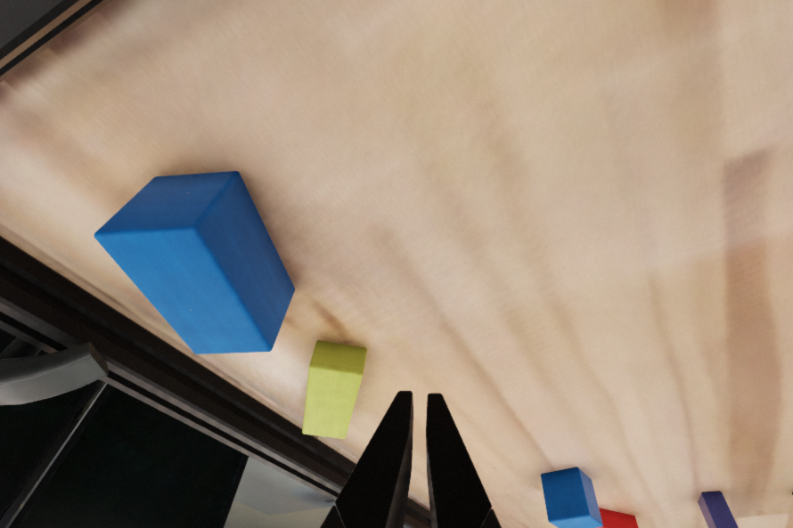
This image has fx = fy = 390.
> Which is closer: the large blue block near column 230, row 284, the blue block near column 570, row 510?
the large blue block
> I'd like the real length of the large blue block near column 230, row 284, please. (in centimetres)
6.7 cm
